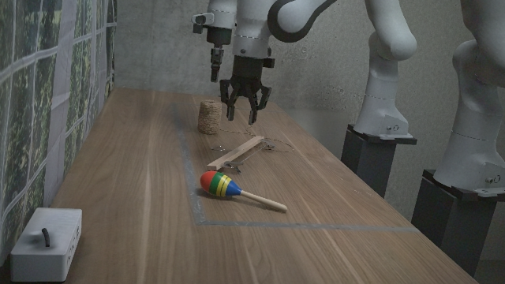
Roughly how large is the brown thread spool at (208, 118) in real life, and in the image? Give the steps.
Real span ~ 11.2 cm
Endpoints: (206, 134), (212, 100)
Span in pixels = sqrt((212 - 206)**2 + (134 - 100)**2) = 35 px
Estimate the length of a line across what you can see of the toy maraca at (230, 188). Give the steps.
Real span ~ 19.1 cm
Endpoints: (200, 178), (286, 207)
Span in pixels = sqrt((286 - 200)**2 + (207 - 178)**2) = 91 px
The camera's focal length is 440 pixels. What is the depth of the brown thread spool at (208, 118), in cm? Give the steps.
Depth = focal length * real span / span in pixels = 440 * 11.2 / 35 = 140.8 cm
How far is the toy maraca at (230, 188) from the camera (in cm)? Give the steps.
Depth = focal length * real span / span in pixels = 440 * 19.1 / 91 = 92.4 cm
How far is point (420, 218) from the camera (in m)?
1.27
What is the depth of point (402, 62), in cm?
217.9
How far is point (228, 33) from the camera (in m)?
1.32
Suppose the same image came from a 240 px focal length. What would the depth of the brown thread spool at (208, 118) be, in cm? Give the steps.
Depth = focal length * real span / span in pixels = 240 * 11.2 / 35 = 76.8 cm
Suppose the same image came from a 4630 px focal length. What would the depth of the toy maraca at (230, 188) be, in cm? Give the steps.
Depth = focal length * real span / span in pixels = 4630 * 19.1 / 91 = 971.8 cm
